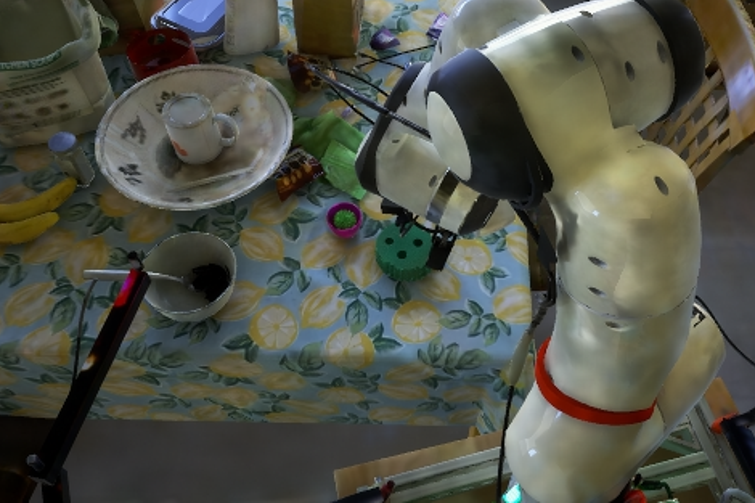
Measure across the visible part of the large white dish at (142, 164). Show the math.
True span ≈ 33.2 cm
Opposite edges: (95, 137), (291, 137)
Apparent span = 291 - 95 = 196 px
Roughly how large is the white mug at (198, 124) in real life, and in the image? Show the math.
True span ≈ 12.2 cm
Opposite edges: (183, 93), (215, 157)
Apparent span = sqrt((215 - 183)^2 + (157 - 93)^2) = 72 px
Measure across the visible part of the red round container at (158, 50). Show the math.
True span ≈ 12.0 cm
Opposite edges: (128, 60), (190, 41)
Apparent span = sqrt((190 - 128)^2 + (60 - 41)^2) = 65 px
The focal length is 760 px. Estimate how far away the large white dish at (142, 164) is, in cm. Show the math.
Distance from the camera = focal length * true span / apparent span = 760 * 33.2 / 196 = 128.7 cm
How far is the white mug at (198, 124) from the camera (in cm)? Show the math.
Distance from the camera = focal length * true span / apparent span = 760 * 12.2 / 72 = 128.8 cm
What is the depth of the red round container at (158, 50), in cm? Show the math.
Distance from the camera = focal length * true span / apparent span = 760 * 12.0 / 65 = 140.3 cm
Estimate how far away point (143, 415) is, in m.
1.360
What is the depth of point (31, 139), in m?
1.351
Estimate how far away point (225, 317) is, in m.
1.193
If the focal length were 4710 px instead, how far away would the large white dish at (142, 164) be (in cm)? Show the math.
Distance from the camera = focal length * true span / apparent span = 4710 * 33.2 / 196 = 797.8 cm
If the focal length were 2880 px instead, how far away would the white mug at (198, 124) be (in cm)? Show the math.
Distance from the camera = focal length * true span / apparent span = 2880 * 12.2 / 72 = 488.0 cm
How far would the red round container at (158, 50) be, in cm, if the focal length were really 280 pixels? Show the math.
Distance from the camera = focal length * true span / apparent span = 280 * 12.0 / 65 = 51.7 cm
